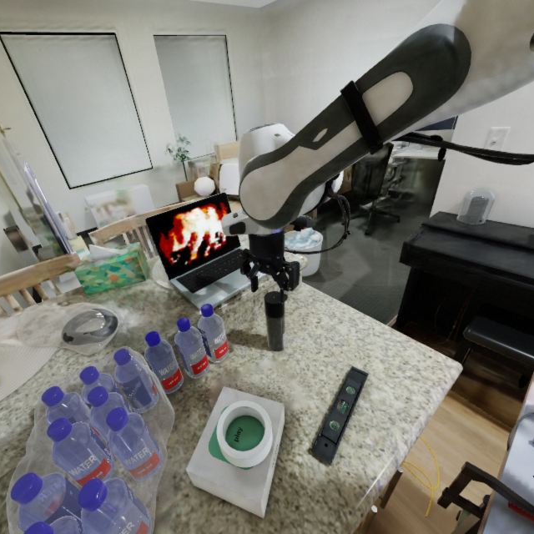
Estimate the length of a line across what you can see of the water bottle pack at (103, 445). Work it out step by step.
Real span ≈ 23.7 cm
Endpoints: (30, 432), (166, 458)
Span in pixels = √((166 − 30)² + (458 − 432)²) = 138 px
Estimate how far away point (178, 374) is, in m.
0.623
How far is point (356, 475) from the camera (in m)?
0.454
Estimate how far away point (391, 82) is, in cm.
21.4
